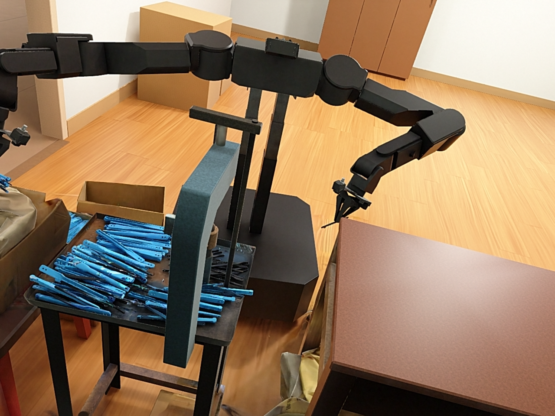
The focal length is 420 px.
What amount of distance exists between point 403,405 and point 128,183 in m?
1.956

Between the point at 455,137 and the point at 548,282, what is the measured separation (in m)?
0.501

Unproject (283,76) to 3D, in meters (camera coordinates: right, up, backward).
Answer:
(0.017, 0.394, -1.255)

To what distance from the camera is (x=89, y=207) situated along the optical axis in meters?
1.492

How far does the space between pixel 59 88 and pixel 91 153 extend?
0.393m

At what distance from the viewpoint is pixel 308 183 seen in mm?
2698

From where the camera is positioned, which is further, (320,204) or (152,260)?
(320,204)

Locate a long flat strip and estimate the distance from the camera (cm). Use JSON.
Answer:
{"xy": [91, 254], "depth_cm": 86.6}

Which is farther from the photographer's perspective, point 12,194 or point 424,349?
point 12,194

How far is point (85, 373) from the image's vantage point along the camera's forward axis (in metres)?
1.372

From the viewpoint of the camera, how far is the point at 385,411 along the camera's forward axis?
0.737 meters

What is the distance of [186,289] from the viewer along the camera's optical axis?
64.1 centimetres

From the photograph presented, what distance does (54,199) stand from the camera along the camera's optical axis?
1.218m

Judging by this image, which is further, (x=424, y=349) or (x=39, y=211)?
(x=39, y=211)

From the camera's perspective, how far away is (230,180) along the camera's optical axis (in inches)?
27.79

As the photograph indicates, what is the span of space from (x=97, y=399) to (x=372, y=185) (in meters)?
0.981

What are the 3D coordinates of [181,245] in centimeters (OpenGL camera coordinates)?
(-13.7, -5.2, -59.5)

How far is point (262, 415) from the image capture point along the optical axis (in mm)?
1370
